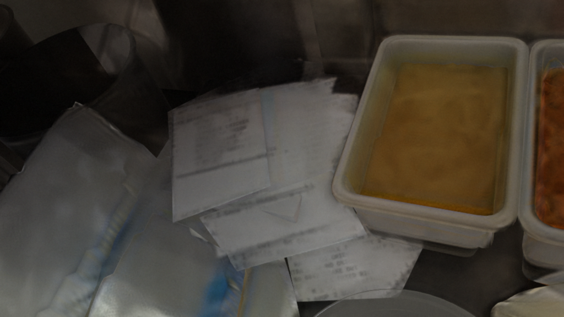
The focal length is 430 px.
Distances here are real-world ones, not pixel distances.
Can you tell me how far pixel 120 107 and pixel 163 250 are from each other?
104 mm

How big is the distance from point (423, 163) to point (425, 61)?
93 mm

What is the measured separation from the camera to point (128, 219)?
0.873 ft

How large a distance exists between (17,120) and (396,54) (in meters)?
0.290

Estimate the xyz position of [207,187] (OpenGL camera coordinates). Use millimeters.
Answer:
(-44, -17, -250)

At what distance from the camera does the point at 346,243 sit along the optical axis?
274mm

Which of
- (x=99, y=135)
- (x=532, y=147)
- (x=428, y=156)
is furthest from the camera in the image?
(x=99, y=135)

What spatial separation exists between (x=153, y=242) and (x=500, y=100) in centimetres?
22.2

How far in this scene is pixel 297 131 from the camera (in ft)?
0.918

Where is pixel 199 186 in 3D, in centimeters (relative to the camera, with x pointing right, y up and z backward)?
(-4.9, -1.7, -25.2)

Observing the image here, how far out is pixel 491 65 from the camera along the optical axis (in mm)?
280

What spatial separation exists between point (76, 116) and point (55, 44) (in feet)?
0.373

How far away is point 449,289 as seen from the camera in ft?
0.825

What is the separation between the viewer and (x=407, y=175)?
0.238 m

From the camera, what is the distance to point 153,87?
0.322 m

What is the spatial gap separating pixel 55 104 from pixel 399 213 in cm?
30.1

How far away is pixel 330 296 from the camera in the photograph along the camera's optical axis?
261 mm

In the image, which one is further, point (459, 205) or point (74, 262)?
point (74, 262)

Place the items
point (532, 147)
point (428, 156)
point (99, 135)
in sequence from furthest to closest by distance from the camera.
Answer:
point (99, 135)
point (428, 156)
point (532, 147)

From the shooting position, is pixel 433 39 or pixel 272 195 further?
pixel 433 39

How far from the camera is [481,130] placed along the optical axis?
242mm

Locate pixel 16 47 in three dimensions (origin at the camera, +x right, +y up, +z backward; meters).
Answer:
(-0.214, 0.090, -0.344)

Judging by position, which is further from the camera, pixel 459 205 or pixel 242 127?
pixel 242 127
